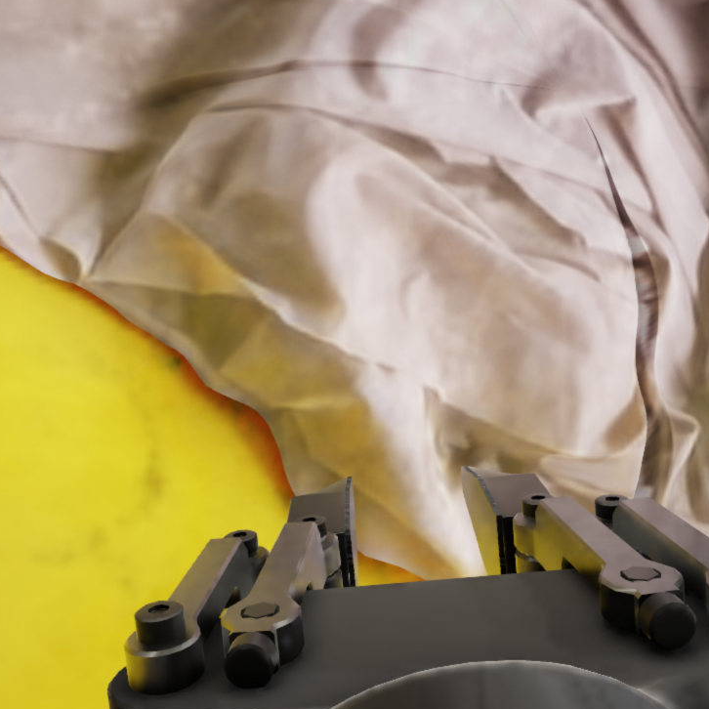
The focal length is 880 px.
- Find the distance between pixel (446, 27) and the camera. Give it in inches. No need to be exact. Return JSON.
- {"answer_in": 10}
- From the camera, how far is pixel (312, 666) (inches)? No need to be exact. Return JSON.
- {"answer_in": 5}
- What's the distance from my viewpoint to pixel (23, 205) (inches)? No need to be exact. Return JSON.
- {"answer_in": 10}
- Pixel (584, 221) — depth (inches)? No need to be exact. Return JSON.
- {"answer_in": 11}
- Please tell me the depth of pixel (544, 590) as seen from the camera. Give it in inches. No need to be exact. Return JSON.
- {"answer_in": 5}
